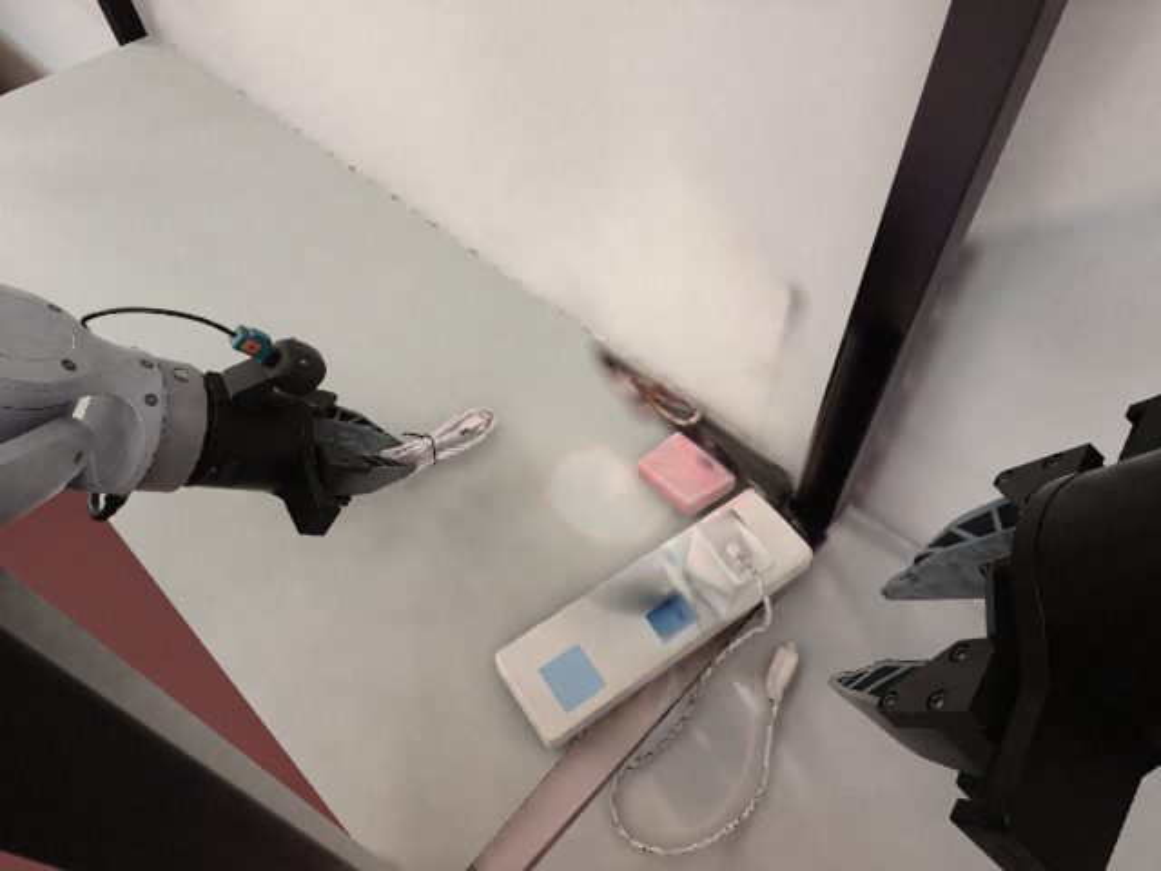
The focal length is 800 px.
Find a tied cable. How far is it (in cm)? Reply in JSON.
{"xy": [418, 449], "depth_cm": 58.3}
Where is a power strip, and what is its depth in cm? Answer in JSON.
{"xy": [655, 594], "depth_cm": 51.9}
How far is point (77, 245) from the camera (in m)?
0.799
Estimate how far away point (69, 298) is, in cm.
75.2
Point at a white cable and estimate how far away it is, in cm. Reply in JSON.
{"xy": [779, 666], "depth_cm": 50.8}
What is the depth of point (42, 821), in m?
0.145
